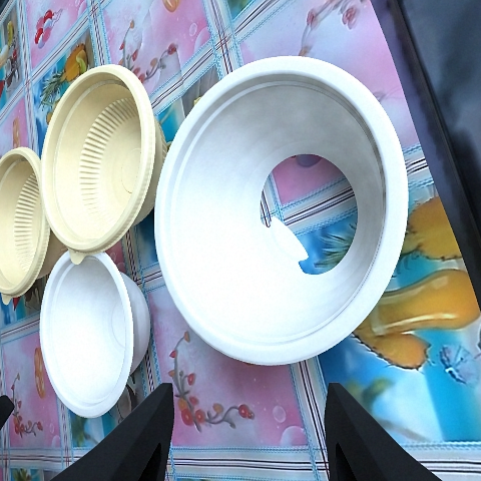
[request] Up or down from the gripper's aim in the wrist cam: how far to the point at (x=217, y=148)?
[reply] 4.2 cm up
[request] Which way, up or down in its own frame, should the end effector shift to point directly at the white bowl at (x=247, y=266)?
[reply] down
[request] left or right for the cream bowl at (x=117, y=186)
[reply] left
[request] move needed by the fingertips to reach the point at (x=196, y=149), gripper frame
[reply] 3.6 cm left, then 4.3 cm up, then 15.7 cm forward
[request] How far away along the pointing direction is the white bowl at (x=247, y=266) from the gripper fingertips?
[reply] roughly 14.7 cm
